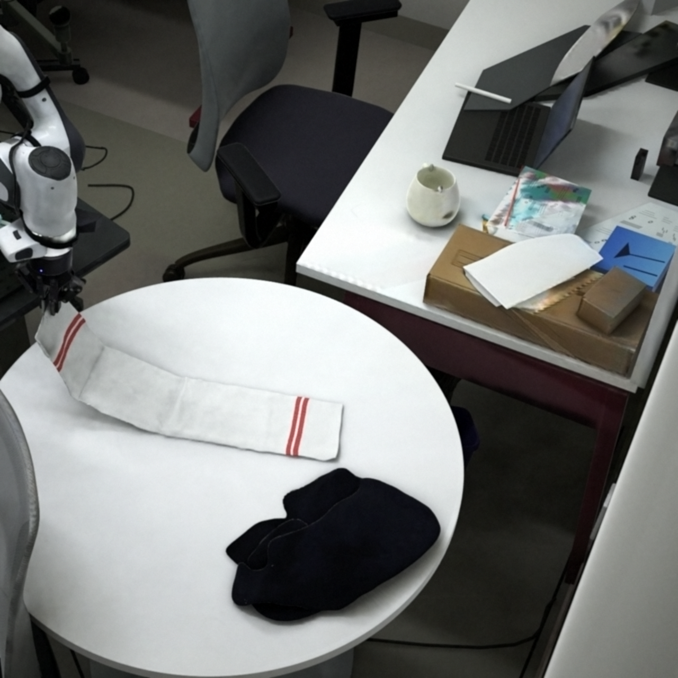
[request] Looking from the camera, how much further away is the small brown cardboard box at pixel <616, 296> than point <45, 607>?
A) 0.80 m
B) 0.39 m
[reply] B) 0.39 m
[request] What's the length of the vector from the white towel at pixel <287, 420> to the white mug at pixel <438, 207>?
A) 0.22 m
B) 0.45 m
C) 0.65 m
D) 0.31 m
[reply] C) 0.65 m
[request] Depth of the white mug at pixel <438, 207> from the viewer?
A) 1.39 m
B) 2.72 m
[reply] B) 2.72 m
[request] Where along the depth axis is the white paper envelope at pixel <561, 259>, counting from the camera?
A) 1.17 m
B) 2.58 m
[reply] B) 2.58 m
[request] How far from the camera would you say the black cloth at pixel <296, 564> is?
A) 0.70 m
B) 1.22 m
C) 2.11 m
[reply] C) 2.11 m
